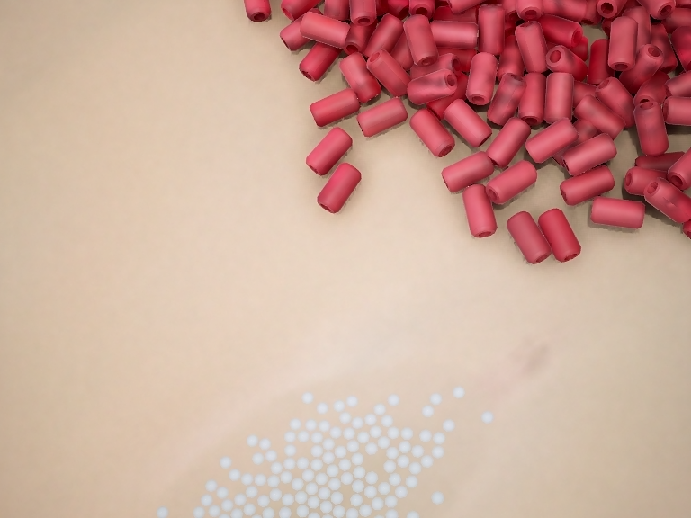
1. I want to know how far the red cylinder at <388, 112> is from the camera.
(A) 15.2 cm (B) 44.5 cm (C) 8.9 cm (D) 26.0 cm
(D) 26.0 cm
2. Please tell me the depth of the spot at pixel <489, 290> as seen from the camera.
(A) 25.1 cm (B) 37.2 cm
(A) 25.1 cm
3. Guess how far the spot at pixel <176, 321> is from the lens.
(A) 25.9 cm (B) 15.9 cm
(A) 25.9 cm
4. Straight-line distance, the spot at pixel <453, 352> to the spot at pixel <170, 217>?
(A) 7.0 cm (B) 13.2 cm (C) 3.7 cm
(A) 7.0 cm
5. For this image, determine the depth of the spot at pixel <327, 84>.
(A) 43.4 cm (B) 27.0 cm (C) 111.6 cm (D) 69.6 cm
(B) 27.0 cm
6. Find out if the spot at pixel <589, 218> is farther than 50 cm from the camera
(A) Yes (B) No
(B) No
7. If you measured straight from the spot at pixel <589, 218> to the red cylinder at <388, 112> with a ruler, what would you get?
(A) 10.3 cm (B) 4.9 cm (C) 1.1 cm (D) 2.3 cm
(B) 4.9 cm
8. Quick one: depth of the spot at pixel <170, 217>?
(A) 5.6 cm (B) 26.6 cm (C) 12.2 cm
(B) 26.6 cm
